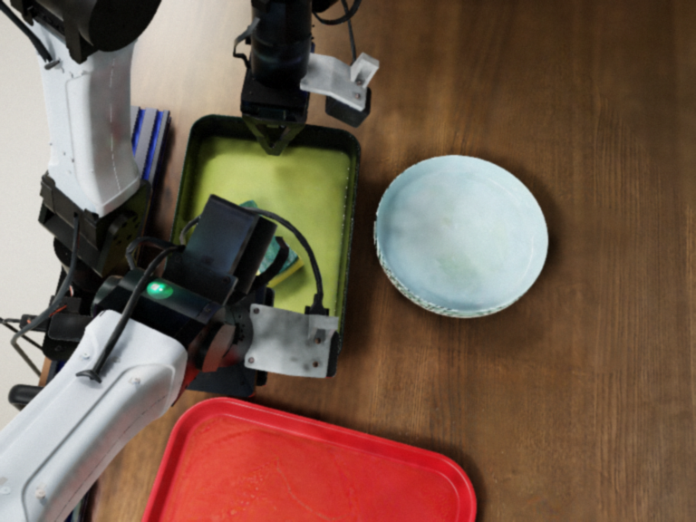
Could you estimate how far the light blue plate at (x=497, y=229) is from the camera? Tell me briefly.
I'd say 93.3 centimetres.
Which of the two, the spot at pixel (x=53, y=333) or the spot at pixel (x=588, y=145), is further from the camera? Tell me briefly.
The spot at pixel (x=588, y=145).
Quick one: depth of the spot at pixel (x=459, y=297)? Tell me briefly.
The camera is 89.7 centimetres from the spot at pixel (x=459, y=297).
What depth would a depth sensor at the camera report for the spot at pixel (x=86, y=336)? Tell me briefly.
That's 51.9 centimetres.
